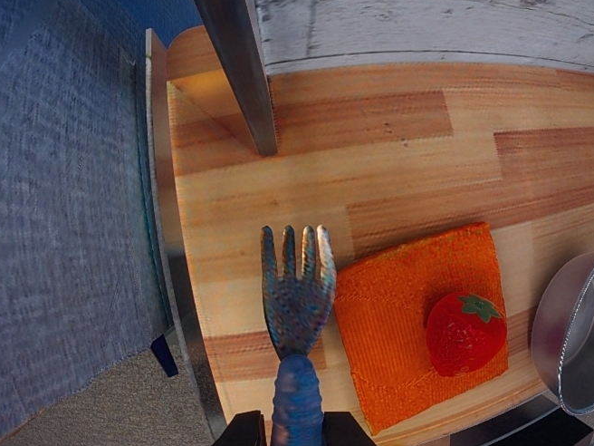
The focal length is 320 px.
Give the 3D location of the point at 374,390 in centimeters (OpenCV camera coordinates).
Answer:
(4.2, 9.2, 15.3)

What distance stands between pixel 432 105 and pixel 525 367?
0.189 m

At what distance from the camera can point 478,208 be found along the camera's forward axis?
164 mm

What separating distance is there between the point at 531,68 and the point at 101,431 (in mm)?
1183

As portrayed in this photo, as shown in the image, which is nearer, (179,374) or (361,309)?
(361,309)

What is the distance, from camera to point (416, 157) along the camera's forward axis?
0.163 meters

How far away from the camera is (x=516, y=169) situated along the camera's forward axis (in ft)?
0.538

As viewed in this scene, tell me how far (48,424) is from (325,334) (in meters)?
1.180

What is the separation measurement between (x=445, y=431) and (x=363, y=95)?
0.221m

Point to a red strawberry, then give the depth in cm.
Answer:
(455, 353), 12.2 cm

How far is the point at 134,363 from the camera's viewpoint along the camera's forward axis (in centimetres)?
68.1

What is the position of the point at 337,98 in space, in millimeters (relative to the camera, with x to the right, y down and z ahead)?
(22, -68, 162)

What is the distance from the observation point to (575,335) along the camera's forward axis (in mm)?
165

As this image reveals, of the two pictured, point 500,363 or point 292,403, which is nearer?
point 292,403

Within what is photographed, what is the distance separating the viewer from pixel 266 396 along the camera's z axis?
16.2cm

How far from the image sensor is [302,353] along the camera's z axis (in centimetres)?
10.9

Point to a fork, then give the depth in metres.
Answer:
[290, 336], 0.110 metres

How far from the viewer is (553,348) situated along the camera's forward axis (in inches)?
5.08

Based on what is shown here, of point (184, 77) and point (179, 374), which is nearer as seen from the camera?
point (184, 77)

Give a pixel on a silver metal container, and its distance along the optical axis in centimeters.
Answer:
(578,365), 15.9 centimeters
